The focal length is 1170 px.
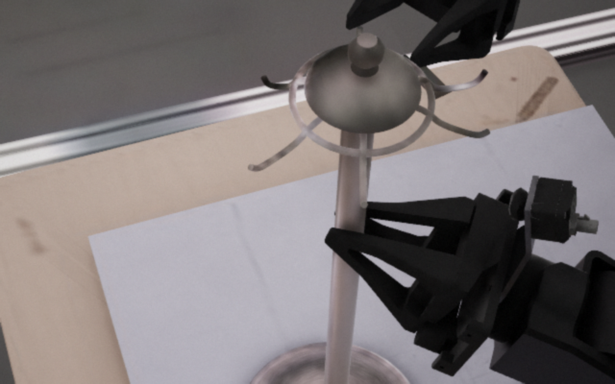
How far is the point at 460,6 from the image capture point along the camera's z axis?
0.813 meters

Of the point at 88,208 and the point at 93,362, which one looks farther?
the point at 88,208

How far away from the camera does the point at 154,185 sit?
3.567ft

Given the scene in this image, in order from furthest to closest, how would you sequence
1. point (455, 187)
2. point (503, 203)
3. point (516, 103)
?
point (516, 103) > point (455, 187) > point (503, 203)

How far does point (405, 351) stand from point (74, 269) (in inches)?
11.80

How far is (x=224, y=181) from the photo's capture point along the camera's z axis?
1093 mm

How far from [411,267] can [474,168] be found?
44.4 cm

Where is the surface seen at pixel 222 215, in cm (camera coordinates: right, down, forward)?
(-7.6, 2.1, 104.7)

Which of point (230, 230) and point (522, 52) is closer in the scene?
point (230, 230)

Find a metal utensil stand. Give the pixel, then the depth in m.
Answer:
[356,90], 0.575 m

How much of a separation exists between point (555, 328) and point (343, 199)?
0.141 metres

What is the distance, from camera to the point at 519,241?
0.668 meters

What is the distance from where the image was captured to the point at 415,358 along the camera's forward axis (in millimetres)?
969

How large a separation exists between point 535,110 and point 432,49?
0.359 metres

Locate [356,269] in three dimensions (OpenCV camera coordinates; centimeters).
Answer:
(3.0, 4.6, 69.7)

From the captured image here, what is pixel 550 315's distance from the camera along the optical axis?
2.178 ft

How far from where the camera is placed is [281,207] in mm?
1055

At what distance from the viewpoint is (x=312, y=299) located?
999 mm
